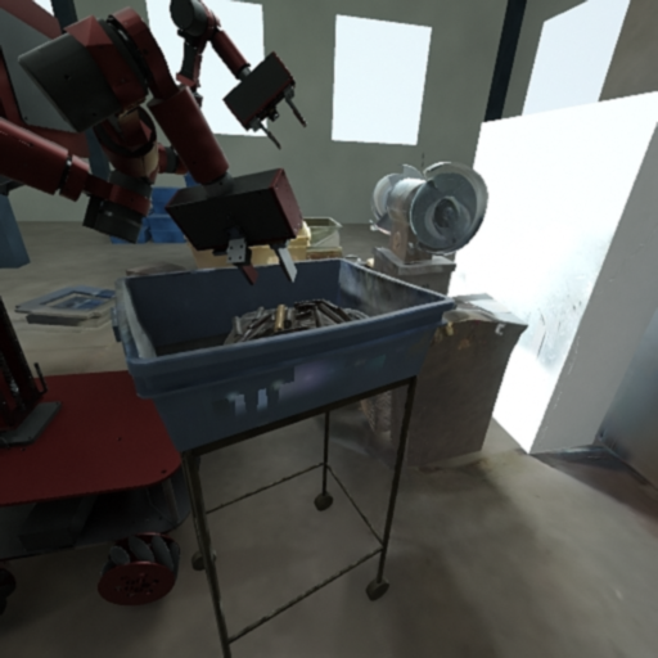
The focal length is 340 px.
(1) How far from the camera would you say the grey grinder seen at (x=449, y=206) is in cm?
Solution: 104.0 cm or so.
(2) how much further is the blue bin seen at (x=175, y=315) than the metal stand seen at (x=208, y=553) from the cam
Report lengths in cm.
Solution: The blue bin seen at (x=175, y=315) is farther by 13.8 cm.
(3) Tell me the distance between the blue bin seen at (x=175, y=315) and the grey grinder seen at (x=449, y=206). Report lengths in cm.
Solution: It comes to 84.5 cm.
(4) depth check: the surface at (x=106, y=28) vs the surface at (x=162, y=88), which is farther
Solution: The surface at (x=162, y=88), it's more distant.
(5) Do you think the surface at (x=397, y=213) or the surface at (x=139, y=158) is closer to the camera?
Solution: The surface at (x=139, y=158) is closer.
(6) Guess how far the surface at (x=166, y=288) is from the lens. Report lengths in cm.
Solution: 63.2 cm.
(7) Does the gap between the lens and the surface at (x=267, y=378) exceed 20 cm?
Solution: Yes
